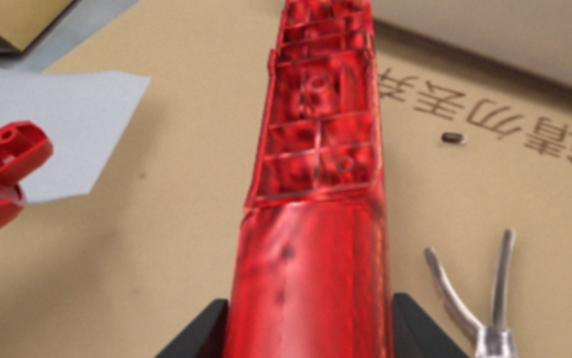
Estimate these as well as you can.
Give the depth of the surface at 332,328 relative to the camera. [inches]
4

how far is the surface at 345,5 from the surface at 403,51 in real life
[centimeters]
11

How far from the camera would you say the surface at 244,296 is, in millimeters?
102

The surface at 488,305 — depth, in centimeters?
17

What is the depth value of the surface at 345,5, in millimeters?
170

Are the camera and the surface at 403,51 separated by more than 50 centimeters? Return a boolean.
false

